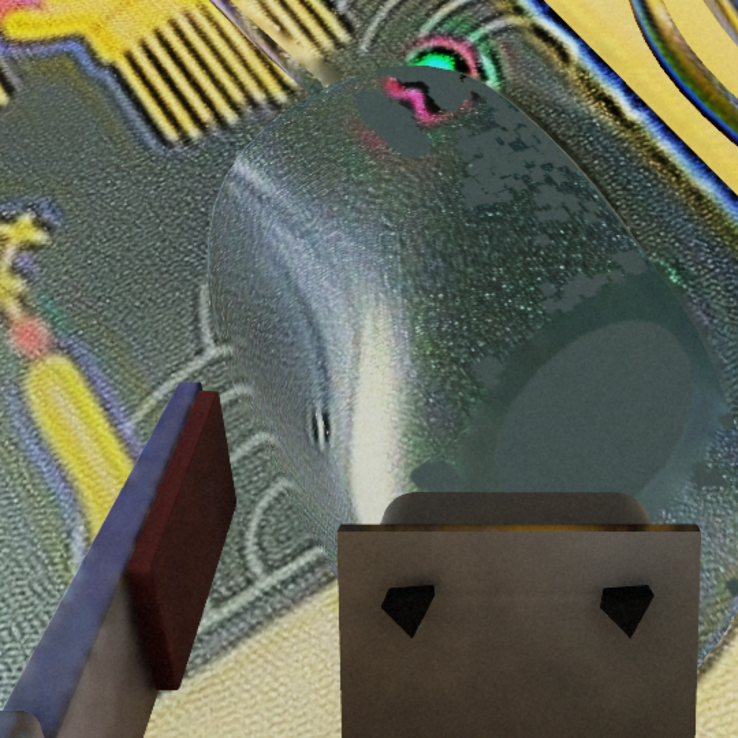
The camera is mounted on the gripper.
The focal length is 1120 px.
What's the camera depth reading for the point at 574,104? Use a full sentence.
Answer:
The z-distance from the camera to the point at 574,104 is 22.5 cm.
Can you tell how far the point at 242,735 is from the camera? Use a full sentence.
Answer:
From where the picture was taken, the point at 242,735 is about 18.0 cm away.
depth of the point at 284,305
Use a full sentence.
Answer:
Seen from the camera, the point at 284,305 lies at a depth of 19.5 cm.
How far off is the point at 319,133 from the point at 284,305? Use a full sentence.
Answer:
The segment joining the point at 284,305 and the point at 319,133 has a length of 4.5 cm.
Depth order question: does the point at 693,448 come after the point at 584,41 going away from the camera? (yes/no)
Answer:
No.
